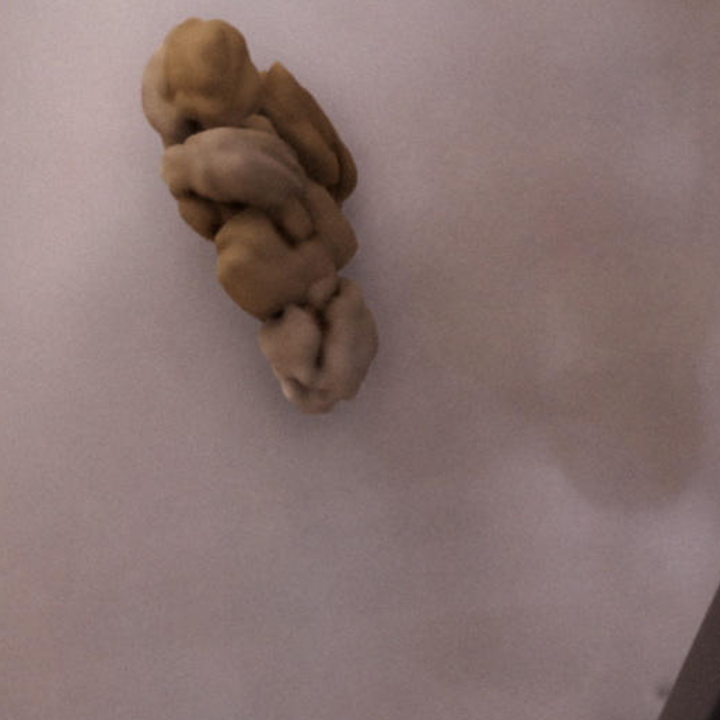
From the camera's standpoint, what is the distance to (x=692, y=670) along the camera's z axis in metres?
0.52

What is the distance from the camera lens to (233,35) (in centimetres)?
95.0

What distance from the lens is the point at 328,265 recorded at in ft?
3.04

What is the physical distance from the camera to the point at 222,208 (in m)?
0.92

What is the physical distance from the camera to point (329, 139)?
37.70 inches

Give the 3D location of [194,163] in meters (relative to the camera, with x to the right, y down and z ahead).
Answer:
(-0.052, -0.062, 0.917)

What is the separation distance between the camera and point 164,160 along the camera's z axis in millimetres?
926

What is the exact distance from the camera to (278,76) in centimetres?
95.5

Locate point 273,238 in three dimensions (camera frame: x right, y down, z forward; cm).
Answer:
(-2.7, -3.8, 91.4)

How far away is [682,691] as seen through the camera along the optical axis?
53.4 centimetres

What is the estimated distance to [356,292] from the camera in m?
0.93
